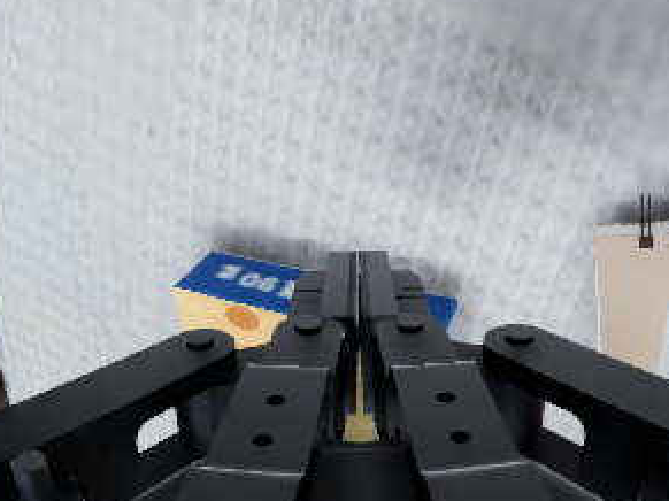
1. Please identify which of the point at [421, 361] and the point at [47, 240] is nearest the camera.
The point at [421, 361].
2. Please identify which of the point at [477, 47] and the point at [134, 267] is nearest the camera.
The point at [477, 47].
3. Please identify which of the point at [141, 364] and the point at [355, 240] is nearest the camera.
The point at [141, 364].
4. How far away from the viewer does the point at [198, 479] sit?
70 millimeters.
5. Between the point at [477, 47] and the point at [47, 240], what's the distance?
197 millimeters.
